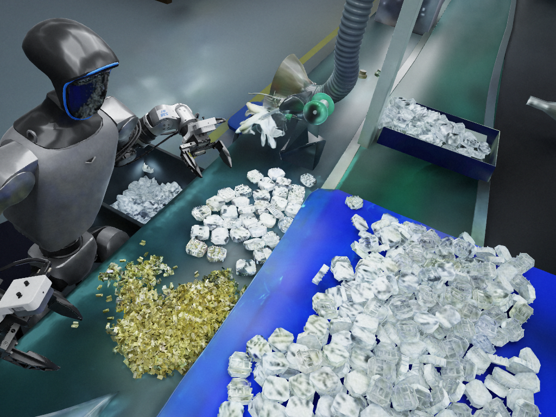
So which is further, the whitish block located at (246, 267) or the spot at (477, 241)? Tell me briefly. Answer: Probably the spot at (477, 241).
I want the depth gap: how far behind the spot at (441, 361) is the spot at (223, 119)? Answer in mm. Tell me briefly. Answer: Depth difference is 224 mm.
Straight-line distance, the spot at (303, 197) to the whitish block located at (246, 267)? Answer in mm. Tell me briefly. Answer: The distance is about 321 mm.
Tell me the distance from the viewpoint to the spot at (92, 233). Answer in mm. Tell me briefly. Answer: It's 1159 mm away.
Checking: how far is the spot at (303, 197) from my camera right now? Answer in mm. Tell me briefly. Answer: Roughly 1305 mm from the viewpoint.
